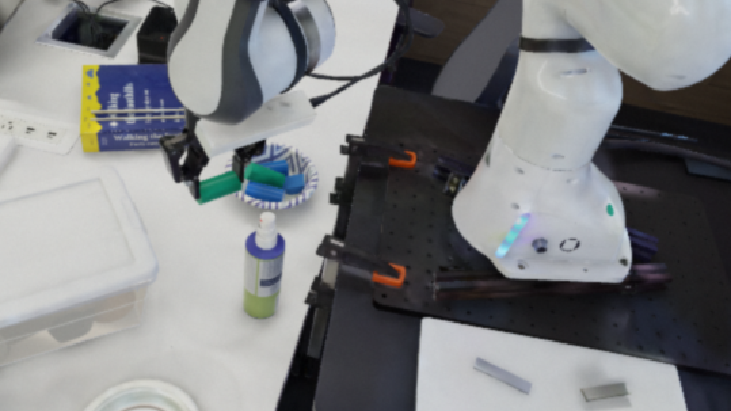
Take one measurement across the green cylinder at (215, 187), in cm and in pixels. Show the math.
Physical size ≈ 5.6 cm
Endpoints: (199, 193), (238, 180)
Apparent size = √((238 − 199)² + (193 − 180)²) = 41 px
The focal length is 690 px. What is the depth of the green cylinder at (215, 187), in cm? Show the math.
Distance = focal length × physical size / apparent size = 690 × 5.6 / 41 = 94.2 cm
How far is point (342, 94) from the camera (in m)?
1.34
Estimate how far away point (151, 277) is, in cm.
84.1
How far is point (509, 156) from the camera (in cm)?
75.3
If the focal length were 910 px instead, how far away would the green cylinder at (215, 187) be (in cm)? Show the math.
Distance = focal length × physical size / apparent size = 910 × 5.6 / 41 = 124.3 cm
